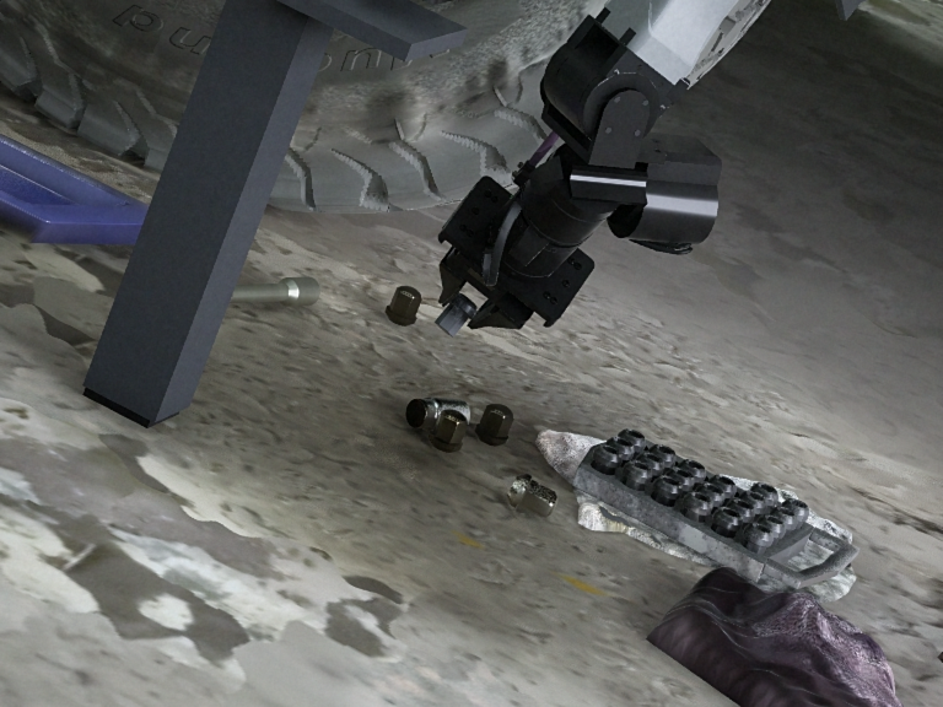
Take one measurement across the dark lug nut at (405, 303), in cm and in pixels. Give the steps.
True size ≈ 3.0 cm
Opposite edges: (396, 323), (413, 288)
Size in the image = sqrt((413 - 396)^2 + (323 - 288)^2) = 39 px
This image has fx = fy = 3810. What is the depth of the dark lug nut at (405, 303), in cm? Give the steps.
Depth = focal length * true size / size in the image = 3810 * 3.0 / 39 = 293.1 cm
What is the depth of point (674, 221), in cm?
260.6
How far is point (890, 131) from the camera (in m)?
4.164
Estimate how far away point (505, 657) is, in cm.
236.5
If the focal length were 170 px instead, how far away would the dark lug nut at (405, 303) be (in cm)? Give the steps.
Depth = focal length * true size / size in the image = 170 * 3.0 / 39 = 13.1 cm
